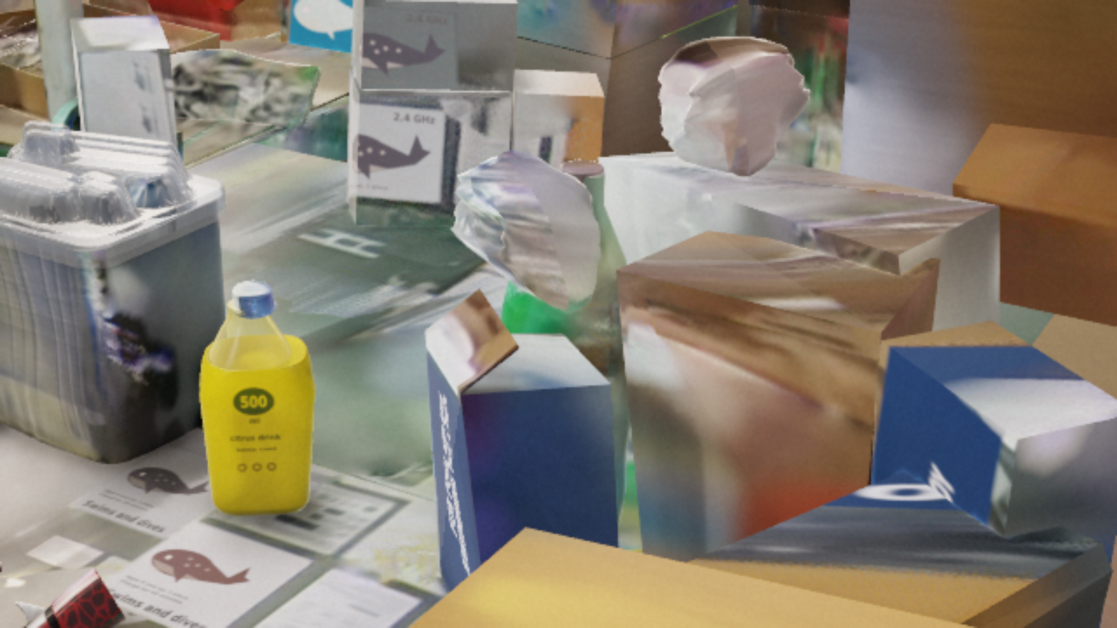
Input: What's the minimum gripper opening that fits around the yellow drink bottle at pixel (269, 442), in metres? No need to be exact.
Output: 0.1 metres.
Input: what length is the yellow drink bottle at pixel (269, 442)
[A] 0.2 metres [B] 0.1 metres [C] 0.3 metres [D] 0.7 metres
Output: A
Input: What's the range from the camera to the translucent plastic lid at pixel (68, 178)?
[A] 3.2 metres [B] 1.5 metres
Output: B
